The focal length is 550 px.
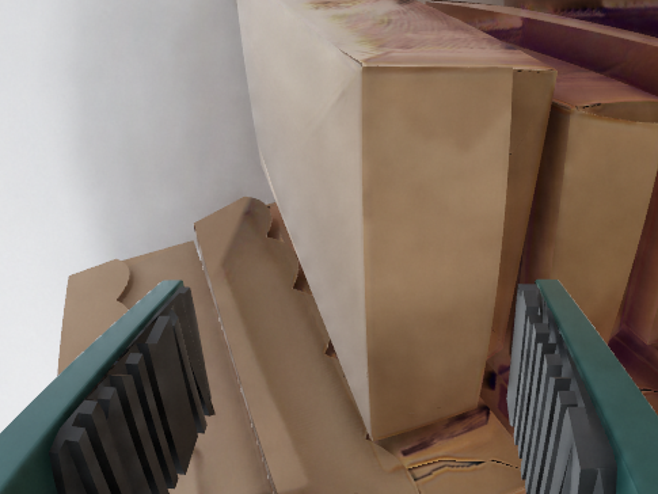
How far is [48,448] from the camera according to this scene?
2.11 inches

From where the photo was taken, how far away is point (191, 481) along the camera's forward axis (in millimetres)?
161

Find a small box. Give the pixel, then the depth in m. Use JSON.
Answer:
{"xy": [415, 141], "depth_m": 0.099}

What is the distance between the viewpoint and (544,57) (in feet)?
0.597

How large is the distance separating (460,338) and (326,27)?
0.264ft

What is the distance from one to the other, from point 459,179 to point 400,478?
3.51 inches

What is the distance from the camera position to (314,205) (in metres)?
0.147

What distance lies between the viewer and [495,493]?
0.137 m

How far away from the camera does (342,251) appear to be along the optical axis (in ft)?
0.415

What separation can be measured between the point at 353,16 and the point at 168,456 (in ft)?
0.362

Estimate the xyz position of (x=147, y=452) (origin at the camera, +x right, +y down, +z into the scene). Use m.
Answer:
(-0.026, 0.028, 0.070)

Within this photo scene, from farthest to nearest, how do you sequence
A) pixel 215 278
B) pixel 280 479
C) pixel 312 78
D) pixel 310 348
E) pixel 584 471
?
pixel 215 278, pixel 310 348, pixel 280 479, pixel 312 78, pixel 584 471

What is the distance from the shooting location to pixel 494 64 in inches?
4.09

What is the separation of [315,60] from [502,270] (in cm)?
7.3

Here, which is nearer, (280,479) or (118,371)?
(118,371)

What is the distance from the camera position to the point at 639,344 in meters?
0.184

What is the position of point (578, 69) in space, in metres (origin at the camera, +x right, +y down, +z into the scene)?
(0.082, -0.062, 0.165)

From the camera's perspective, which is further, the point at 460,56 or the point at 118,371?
the point at 460,56
